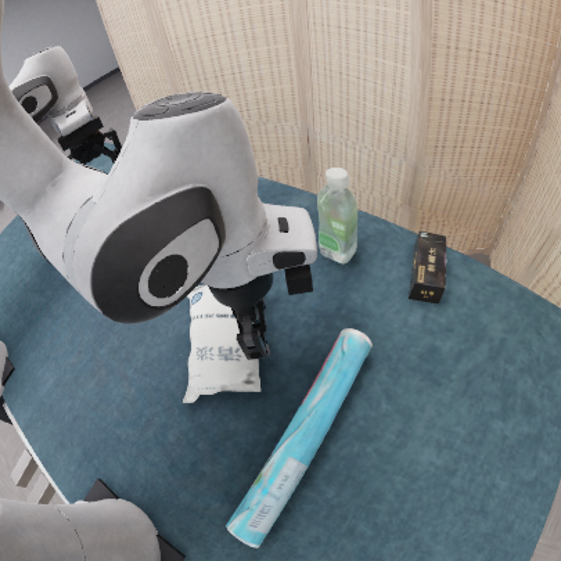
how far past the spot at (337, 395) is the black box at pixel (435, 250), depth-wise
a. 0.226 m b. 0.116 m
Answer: b. 0.116 m
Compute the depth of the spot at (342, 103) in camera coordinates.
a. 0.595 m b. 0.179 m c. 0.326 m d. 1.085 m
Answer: d. 1.085 m
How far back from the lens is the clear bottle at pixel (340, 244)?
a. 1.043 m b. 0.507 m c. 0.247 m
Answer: b. 0.507 m
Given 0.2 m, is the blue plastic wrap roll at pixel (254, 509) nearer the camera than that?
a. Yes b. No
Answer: b. No
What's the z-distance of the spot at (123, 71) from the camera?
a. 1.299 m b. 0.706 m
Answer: a. 1.299 m
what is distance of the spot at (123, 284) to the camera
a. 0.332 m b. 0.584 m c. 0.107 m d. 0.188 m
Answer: d. 0.188 m
